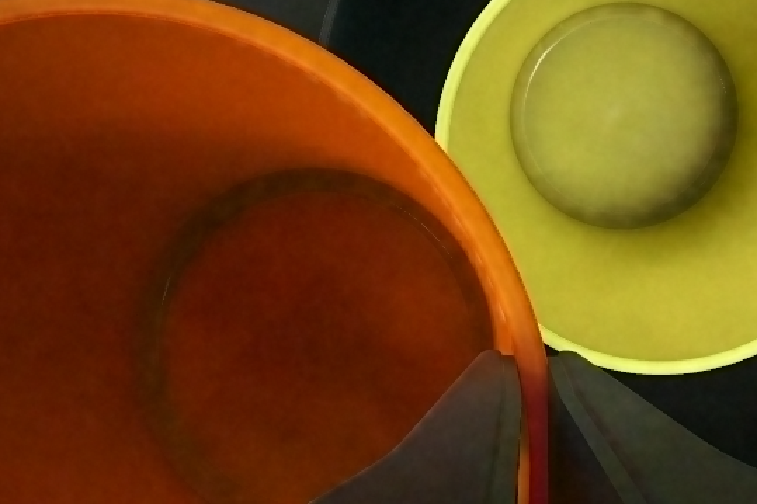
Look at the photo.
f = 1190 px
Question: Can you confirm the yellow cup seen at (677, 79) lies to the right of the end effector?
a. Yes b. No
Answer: a

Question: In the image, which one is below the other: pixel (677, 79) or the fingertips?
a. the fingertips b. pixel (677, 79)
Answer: a

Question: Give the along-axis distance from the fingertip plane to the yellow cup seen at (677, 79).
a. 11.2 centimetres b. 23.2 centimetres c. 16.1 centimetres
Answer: c

